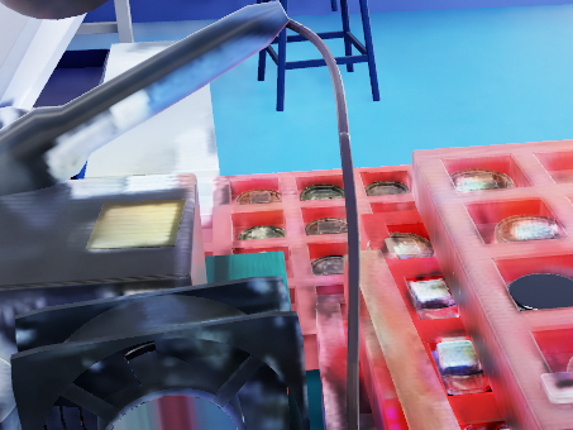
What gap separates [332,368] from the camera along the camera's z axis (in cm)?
68.7

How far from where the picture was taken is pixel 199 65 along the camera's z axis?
0.547 meters

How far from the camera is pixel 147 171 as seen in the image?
110.1 centimetres

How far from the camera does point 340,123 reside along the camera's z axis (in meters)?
0.461

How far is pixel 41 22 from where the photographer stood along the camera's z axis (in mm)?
1030

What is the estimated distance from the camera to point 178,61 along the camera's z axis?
0.547m

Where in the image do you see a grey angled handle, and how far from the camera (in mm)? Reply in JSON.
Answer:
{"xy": [29, 162], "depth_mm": 554}

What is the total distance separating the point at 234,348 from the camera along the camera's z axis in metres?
0.437

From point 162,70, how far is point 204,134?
2.121 feet

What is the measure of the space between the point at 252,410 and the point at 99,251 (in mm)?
111

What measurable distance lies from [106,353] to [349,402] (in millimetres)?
105

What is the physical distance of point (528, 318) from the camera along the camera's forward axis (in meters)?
0.534

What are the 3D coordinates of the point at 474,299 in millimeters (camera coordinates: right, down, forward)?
(108, 48, 564)

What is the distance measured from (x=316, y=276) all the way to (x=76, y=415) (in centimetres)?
40.2

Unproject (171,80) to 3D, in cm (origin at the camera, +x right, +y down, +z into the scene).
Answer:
(-6.1, -7.2, 54.8)
